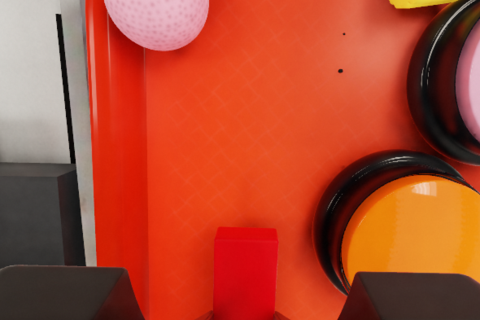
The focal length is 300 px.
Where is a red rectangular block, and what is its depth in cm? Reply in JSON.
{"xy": [235, 304], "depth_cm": 13.5}
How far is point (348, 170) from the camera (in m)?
0.149
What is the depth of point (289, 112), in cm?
15.1
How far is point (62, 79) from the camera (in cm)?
16.6
